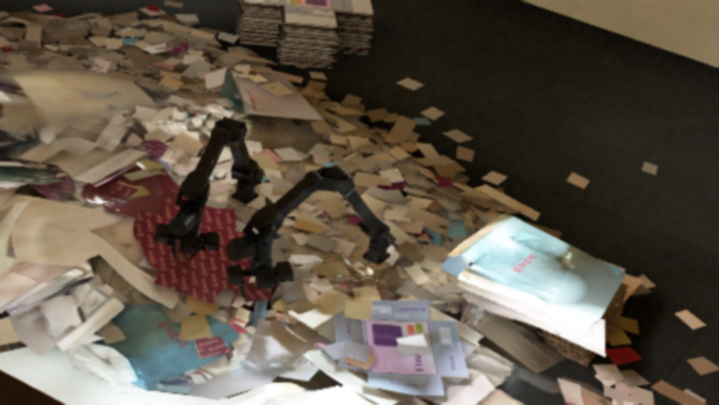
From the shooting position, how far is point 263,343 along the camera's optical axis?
400.1cm

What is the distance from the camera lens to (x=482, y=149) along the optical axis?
5.283 metres

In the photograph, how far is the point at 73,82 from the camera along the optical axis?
5102mm

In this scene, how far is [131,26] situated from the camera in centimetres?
564.2

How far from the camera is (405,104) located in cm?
551.4

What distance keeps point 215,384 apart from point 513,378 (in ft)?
2.842

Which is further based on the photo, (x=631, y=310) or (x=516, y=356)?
(x=631, y=310)

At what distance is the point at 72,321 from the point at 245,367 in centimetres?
49.4

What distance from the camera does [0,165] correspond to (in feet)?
14.708

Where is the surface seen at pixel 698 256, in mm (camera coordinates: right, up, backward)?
(1147, -183, -4835)

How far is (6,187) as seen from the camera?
13.631 feet

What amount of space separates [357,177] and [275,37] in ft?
3.819

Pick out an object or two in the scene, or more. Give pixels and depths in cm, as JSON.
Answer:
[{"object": "light blue printed packaging", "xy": [539, 272], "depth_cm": 421.0}, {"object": "teal blue printed sheet", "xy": [159, 333], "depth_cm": 399.9}]

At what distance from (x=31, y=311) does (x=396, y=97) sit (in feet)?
6.805

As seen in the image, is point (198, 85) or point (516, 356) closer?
point (516, 356)

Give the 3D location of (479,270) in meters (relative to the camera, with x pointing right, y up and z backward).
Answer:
(0.351, -0.199, -4.177)

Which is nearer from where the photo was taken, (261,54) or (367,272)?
(367,272)

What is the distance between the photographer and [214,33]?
5798mm
